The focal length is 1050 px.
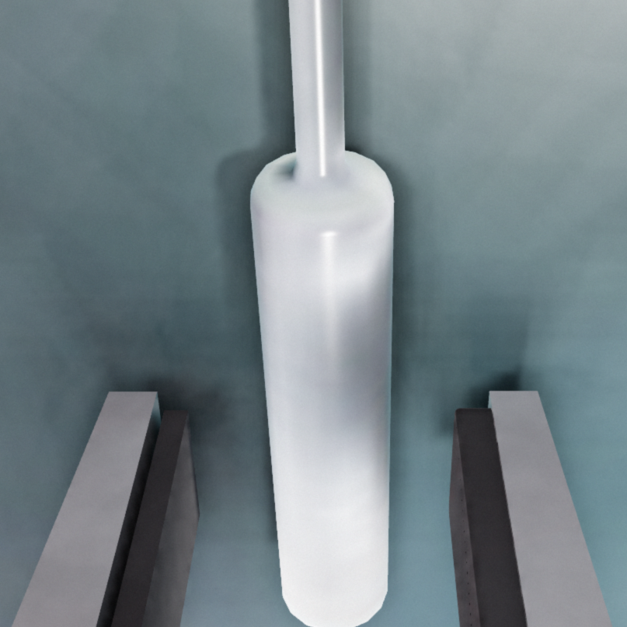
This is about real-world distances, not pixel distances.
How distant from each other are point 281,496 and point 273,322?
0.80 inches

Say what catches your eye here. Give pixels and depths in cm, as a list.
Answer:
- metallic cylinder (342, 423): 8.4 cm

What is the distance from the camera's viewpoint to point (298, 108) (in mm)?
71

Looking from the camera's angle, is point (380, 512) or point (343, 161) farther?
point (380, 512)

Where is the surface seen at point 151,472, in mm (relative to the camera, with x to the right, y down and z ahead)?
(-13, 12, 83)

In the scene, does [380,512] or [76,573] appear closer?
[76,573]

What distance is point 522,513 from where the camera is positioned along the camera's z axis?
0.077m

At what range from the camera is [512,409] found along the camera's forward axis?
87mm

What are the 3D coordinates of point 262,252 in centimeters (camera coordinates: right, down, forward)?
(-0.4, -0.4, 7.6)

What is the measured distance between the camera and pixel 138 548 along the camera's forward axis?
7.6cm

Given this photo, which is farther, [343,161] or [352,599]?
[352,599]

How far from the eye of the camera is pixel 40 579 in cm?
7.3

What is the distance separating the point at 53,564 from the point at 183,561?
0.015 meters

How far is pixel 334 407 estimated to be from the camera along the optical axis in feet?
0.273

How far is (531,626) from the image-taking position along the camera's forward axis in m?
0.069

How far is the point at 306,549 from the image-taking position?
0.095 metres

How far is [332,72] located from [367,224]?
0.011 metres

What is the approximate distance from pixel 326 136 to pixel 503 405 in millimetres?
29
